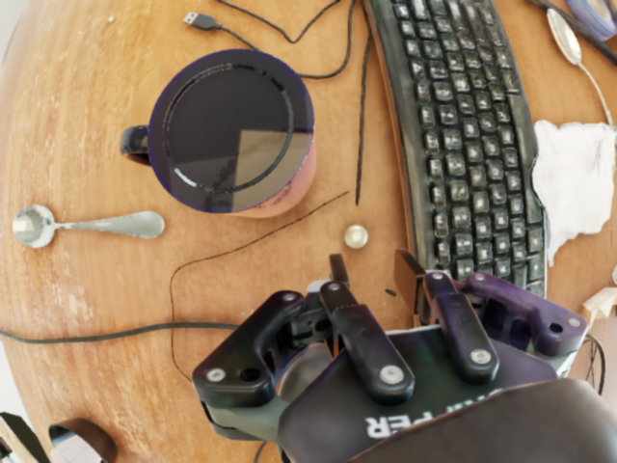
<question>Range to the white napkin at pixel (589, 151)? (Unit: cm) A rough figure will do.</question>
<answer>18 cm.</answer>
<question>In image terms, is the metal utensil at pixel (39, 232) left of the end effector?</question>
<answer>Yes.</answer>
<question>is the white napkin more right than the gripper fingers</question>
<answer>Yes.</answer>
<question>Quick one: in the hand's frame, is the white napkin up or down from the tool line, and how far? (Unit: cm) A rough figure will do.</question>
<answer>Up: 8 cm.</answer>
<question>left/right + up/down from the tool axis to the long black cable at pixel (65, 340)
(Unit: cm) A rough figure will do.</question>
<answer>Left: 28 cm and down: 10 cm.</answer>
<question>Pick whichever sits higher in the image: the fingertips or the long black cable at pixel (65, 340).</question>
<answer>The fingertips.</answer>
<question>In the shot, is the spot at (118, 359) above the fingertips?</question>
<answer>No.</answer>
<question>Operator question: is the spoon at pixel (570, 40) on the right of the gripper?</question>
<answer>Yes.</answer>
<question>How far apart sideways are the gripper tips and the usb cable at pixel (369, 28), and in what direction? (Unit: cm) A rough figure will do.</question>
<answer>Right: 2 cm.</answer>
